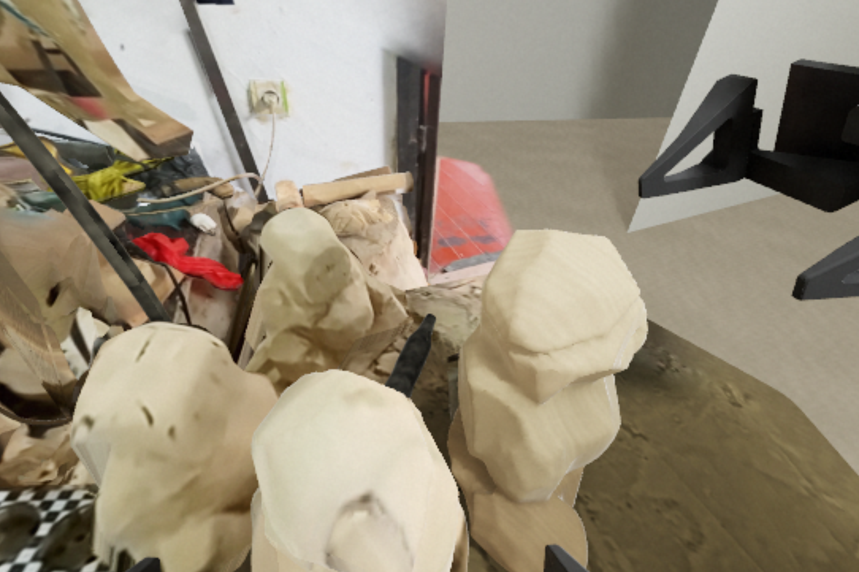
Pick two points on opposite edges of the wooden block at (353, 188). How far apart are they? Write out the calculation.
Physical size ~ 22.1 cm
Endpoints: (304, 195), (413, 181)
Size in the image = sqrt((413 - 304)**2 + (195 - 181)**2) = 110 px
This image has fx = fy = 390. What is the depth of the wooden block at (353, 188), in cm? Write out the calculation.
Distance = focal length * physical size / size in the image = 390 * 22.1 / 110 = 78.4 cm
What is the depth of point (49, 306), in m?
0.428
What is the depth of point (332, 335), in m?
0.310
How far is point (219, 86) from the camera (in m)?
0.831
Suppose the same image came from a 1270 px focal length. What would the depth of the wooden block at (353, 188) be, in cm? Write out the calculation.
Distance = focal length * physical size / size in the image = 1270 * 22.1 / 110 = 255.2 cm
